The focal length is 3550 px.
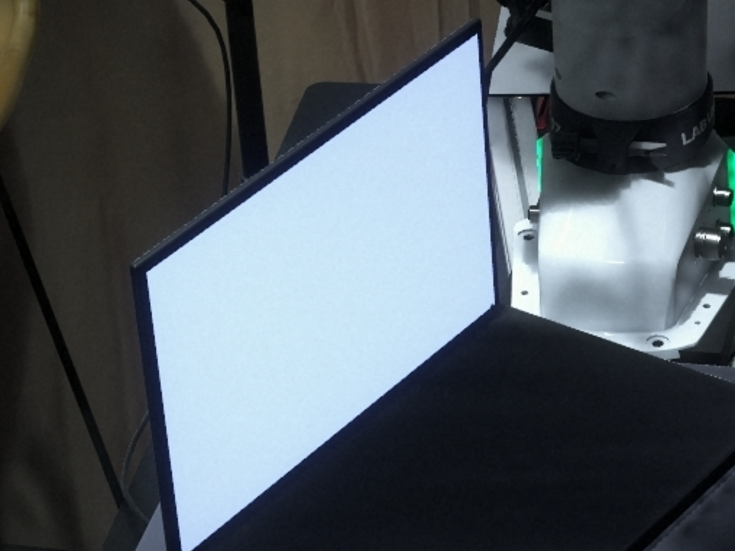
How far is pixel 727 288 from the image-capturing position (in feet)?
8.439

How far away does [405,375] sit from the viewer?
2.394 m

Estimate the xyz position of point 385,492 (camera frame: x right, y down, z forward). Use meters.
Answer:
(0.012, 0.140, 2.287)

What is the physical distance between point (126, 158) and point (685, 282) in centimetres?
114.8

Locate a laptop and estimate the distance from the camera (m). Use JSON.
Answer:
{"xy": [453, 421], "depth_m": 2.349}

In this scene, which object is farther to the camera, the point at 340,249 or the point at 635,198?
the point at 635,198

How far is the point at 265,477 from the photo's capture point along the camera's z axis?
7.518 ft

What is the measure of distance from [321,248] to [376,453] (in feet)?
0.490

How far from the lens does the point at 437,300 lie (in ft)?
7.873

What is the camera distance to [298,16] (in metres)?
3.433

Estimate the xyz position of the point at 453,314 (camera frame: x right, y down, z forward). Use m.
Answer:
(0.059, 0.027, 2.421)

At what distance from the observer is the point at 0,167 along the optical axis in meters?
3.626

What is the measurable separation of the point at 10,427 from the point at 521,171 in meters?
1.177

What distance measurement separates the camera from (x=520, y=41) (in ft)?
9.013

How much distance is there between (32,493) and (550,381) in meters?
1.569

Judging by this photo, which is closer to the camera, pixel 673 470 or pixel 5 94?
pixel 673 470

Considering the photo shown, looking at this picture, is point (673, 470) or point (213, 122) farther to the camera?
point (213, 122)

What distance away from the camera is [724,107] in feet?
9.644
